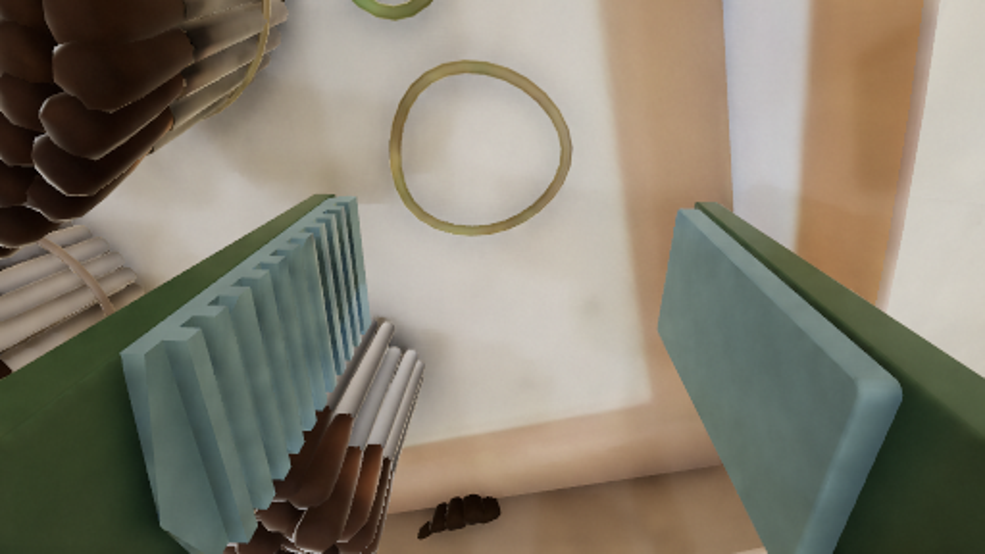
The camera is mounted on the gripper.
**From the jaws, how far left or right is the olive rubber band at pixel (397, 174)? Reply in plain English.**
28mm left, roughly.

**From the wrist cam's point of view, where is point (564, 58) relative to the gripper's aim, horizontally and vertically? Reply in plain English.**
Approximately 11mm right and 32mm up.

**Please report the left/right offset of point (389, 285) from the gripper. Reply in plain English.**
34mm left, approximately.

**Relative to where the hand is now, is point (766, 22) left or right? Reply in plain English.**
Right, no doubt.

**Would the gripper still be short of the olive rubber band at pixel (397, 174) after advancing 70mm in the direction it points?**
No.

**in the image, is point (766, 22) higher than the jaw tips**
Yes.

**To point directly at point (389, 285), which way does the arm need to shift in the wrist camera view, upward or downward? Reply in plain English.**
The gripper should go down.

